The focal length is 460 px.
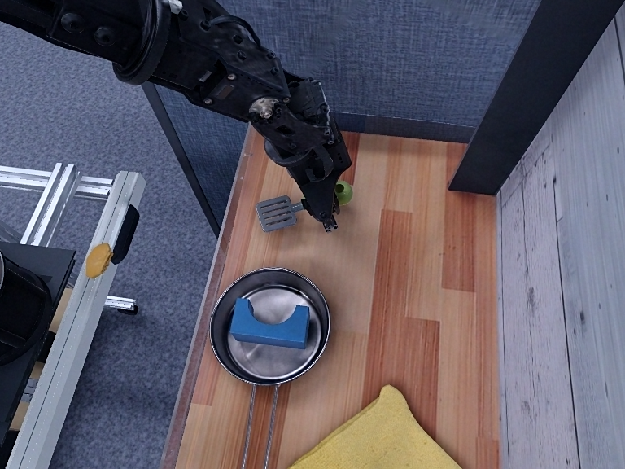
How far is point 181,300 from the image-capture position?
1045 millimetres

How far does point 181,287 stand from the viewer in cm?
105.9

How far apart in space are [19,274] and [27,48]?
1330mm

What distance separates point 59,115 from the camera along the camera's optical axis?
4.211ft

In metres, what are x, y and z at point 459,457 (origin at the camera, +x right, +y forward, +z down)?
(0.115, 0.360, 0.174)

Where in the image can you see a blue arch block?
(282, 335)

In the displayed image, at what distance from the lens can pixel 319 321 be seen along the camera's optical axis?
406 mm

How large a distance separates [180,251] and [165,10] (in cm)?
93.4

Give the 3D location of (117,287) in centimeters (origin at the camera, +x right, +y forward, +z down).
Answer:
(-44.9, 106.3, 12.1)

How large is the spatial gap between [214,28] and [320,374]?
276mm

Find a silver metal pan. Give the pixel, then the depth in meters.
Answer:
(246, 360), 0.394 meters

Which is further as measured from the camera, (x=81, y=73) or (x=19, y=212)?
(x=81, y=73)

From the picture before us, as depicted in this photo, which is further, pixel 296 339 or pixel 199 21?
pixel 296 339

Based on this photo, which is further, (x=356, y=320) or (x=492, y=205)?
(x=492, y=205)

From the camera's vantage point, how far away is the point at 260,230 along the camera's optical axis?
448 millimetres

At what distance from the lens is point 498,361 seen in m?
0.39

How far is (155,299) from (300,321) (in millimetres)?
761

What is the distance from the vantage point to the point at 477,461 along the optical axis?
0.36 m

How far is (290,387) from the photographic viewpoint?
38.5cm
